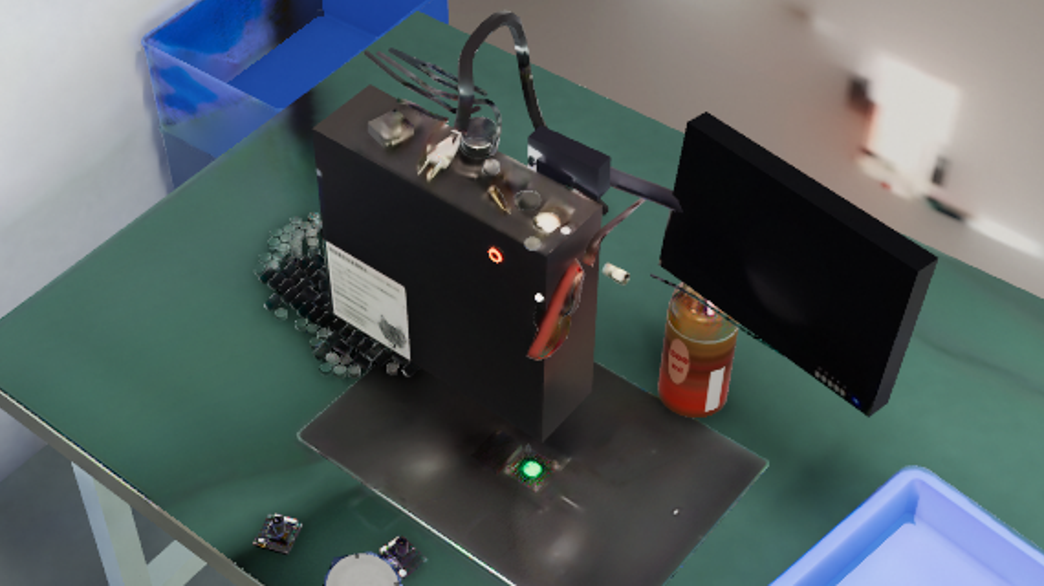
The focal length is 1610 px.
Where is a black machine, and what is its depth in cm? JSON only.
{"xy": [403, 266], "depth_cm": 150.5}
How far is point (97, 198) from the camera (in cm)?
250.5
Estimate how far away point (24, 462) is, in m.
2.635
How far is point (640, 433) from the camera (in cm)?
166.3
